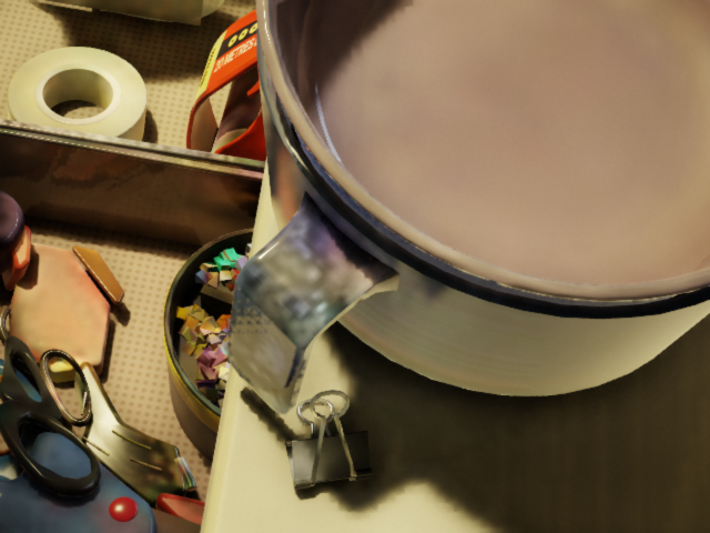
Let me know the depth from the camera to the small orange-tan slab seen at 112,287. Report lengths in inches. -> 19.9
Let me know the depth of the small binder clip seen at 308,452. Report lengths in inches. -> 10.4
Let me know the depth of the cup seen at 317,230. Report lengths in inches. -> 9.8
